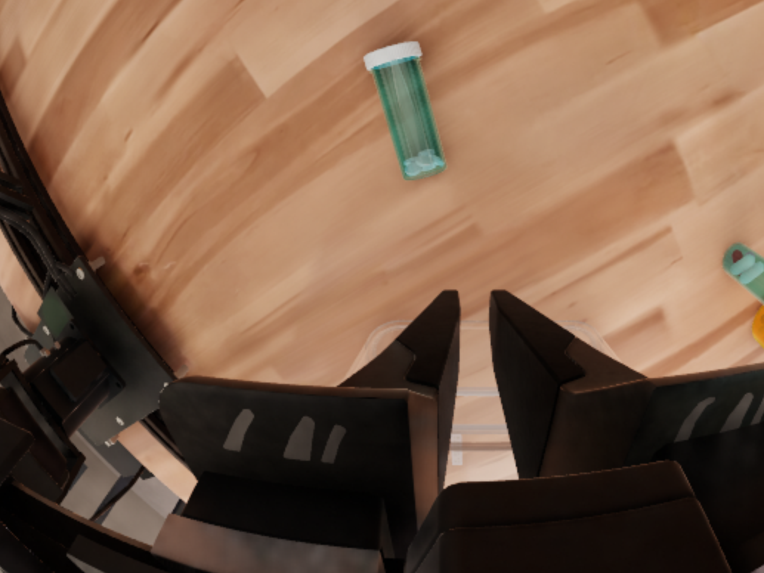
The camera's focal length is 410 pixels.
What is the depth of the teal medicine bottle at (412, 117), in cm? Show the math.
Actual size ≈ 2.1 cm
Opposite edges: (387, 124), (432, 113)
Size in pixels = √((432 − 387)² + (124 − 113)²) = 46 px
Depth = focal length × actual size / size in pixels = 410 × 2.1 / 46 = 18.7 cm
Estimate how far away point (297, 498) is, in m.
0.039
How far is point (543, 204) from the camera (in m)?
0.209
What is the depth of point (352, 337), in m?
0.248
